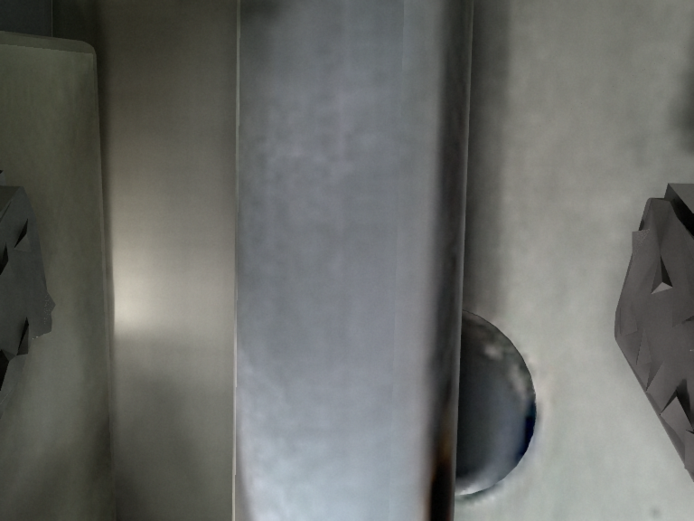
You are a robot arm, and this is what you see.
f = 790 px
camera to point [315, 502] distance pls
Report lengths in mm. -> about 83 mm
camera to point [435, 402] distance pls
Report lengths in mm. -> about 85 mm
camera to point [40, 236] distance pls
Report lengths in mm. -> about 112 mm
